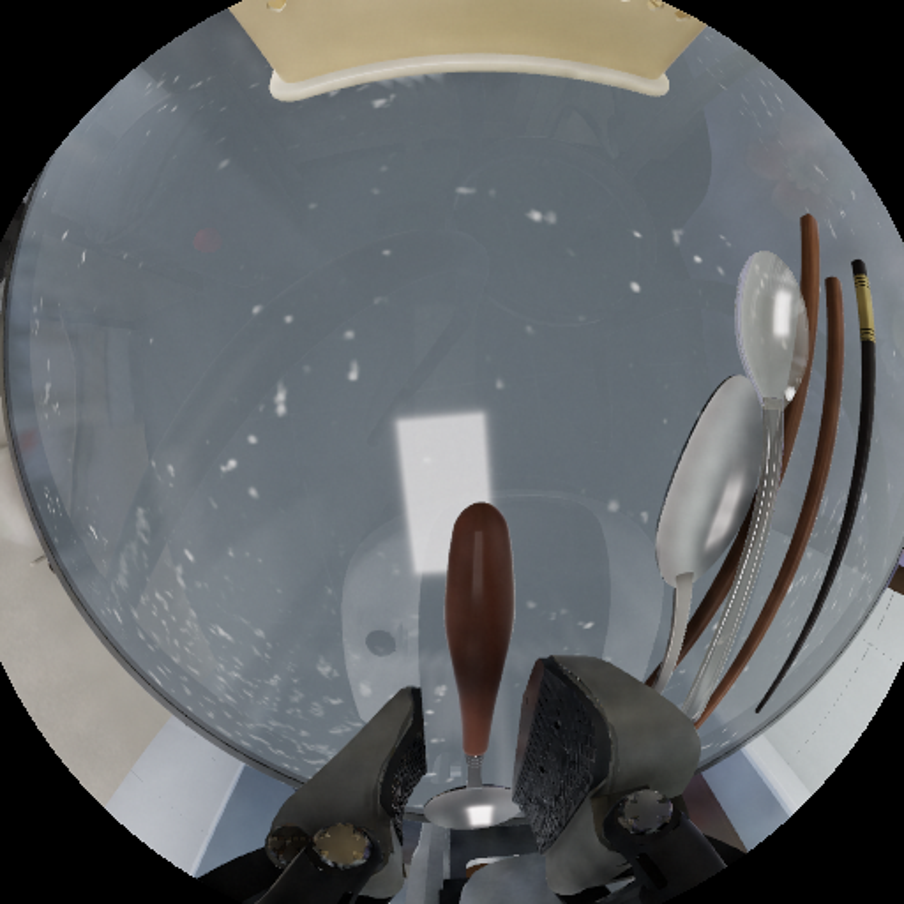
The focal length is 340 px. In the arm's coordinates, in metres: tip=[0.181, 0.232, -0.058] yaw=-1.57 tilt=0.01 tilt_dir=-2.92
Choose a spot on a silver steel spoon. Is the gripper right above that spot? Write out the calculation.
Silver steel spoon: at (682, 541)
Spot straight below the gripper: (470, 668)
Offset right in the picture ≈ 0.059 m
Offset up in the picture ≈ 0.038 m
Picture right, in the arm's axes = (cos(yaw), sin(yaw)) = (cos(-1.57), sin(-1.57)) = (0.001, -1.000)
Picture up, in the arm's axes = (-sin(yaw), cos(yaw)) = (1.000, 0.001)
Move = offset right * picture right + offset up * picture up = 0.059 * (0.001, -1.000) + 0.038 * (1.000, 0.001) = (0.038, -0.059) m
Target = tip + move = (0.181, 0.232) + (0.038, -0.059) = (0.219, 0.173) m
Distance to move = sqrt(0.038^2 + (-0.059)^2) = 0.070 m
Lined up (within 0.02 m)? 0.070 >= 0.02, so no
